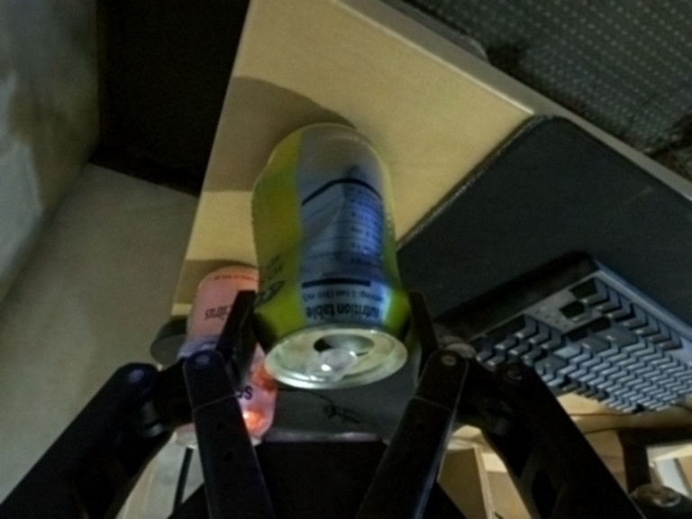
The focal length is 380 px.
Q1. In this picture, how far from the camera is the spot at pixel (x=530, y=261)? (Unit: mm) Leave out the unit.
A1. 285

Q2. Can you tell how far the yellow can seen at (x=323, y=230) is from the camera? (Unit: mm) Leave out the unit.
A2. 138

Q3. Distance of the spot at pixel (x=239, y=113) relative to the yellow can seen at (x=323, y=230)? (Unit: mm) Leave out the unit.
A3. 95

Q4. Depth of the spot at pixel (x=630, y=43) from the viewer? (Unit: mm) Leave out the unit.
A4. 902

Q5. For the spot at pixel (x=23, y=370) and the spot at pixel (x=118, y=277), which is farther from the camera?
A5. spot at pixel (x=118, y=277)

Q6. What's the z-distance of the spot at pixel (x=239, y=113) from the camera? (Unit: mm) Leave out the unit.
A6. 192

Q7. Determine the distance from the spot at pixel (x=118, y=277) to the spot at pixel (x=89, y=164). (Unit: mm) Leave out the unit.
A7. 358

